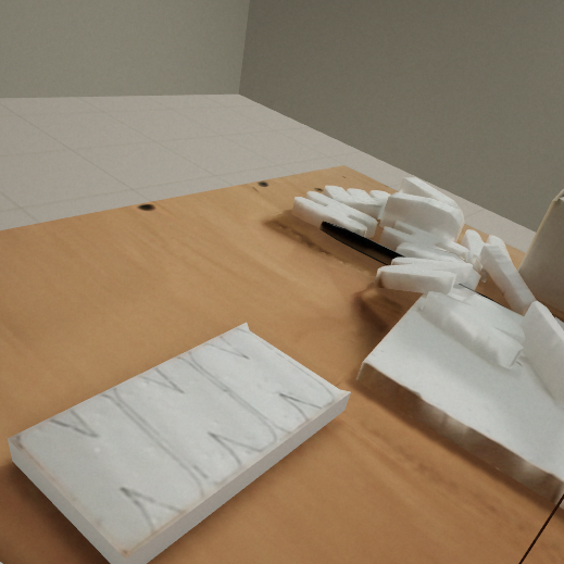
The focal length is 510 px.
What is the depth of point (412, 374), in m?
0.252
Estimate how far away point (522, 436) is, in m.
0.234
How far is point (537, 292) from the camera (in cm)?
37.8
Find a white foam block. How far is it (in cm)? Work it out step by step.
Pixel: (235, 411)
Edges: (62, 512), (275, 347)
Size in the image = sqrt((275 - 62)**2 + (512 - 347)**2) = 269 px
Actual size ~ 11.3 cm
Distance from the camera = focal length * actual size / size in the image = 510 * 11.3 / 269 = 21.4 cm
